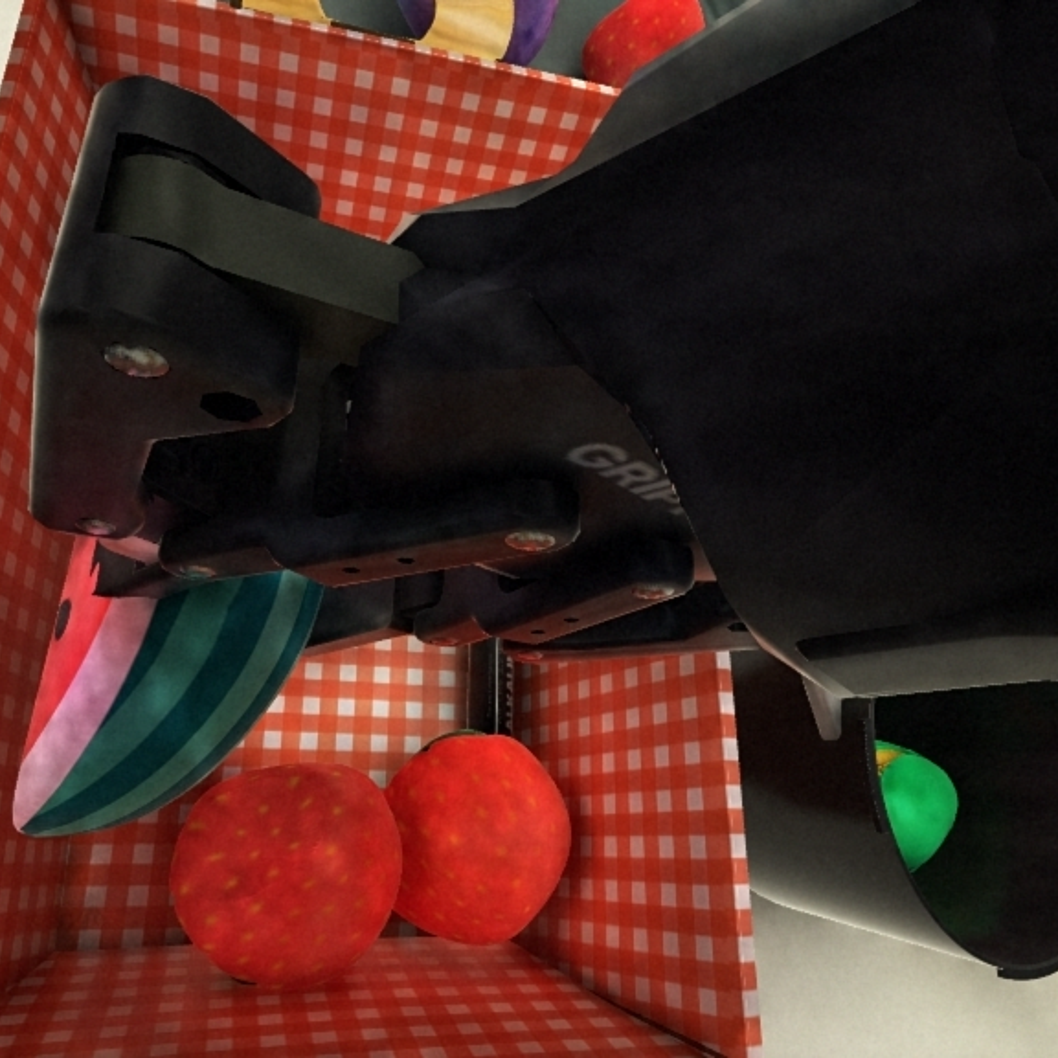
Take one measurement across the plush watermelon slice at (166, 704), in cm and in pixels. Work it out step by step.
Actual size ~ 4.0 cm
Endpoints: (42, 674), (255, 726)
Apparent size = sqrt((255 - 42)**2 + (726 - 674)**2) = 219 px
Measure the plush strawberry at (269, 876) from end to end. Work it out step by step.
Actual size ~ 5.3 cm
Endpoints: (169, 876), (400, 876)
Apparent size = 400 - 169 = 231 px
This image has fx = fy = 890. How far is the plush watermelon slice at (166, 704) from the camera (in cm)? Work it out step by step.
Distance = focal length * actual size / apparent size = 890 * 4.0 / 219 = 16.3 cm
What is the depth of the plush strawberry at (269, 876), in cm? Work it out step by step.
Distance = focal length * actual size / apparent size = 890 * 5.3 / 231 = 20.4 cm
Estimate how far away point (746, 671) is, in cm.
26.1
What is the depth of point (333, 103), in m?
0.261
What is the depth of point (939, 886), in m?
0.285
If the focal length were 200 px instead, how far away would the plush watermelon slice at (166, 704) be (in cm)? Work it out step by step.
Distance = focal length * actual size / apparent size = 200 * 4.0 / 219 = 3.7 cm
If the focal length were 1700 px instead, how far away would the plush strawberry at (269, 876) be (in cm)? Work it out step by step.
Distance = focal length * actual size / apparent size = 1700 * 5.3 / 231 = 39.0 cm
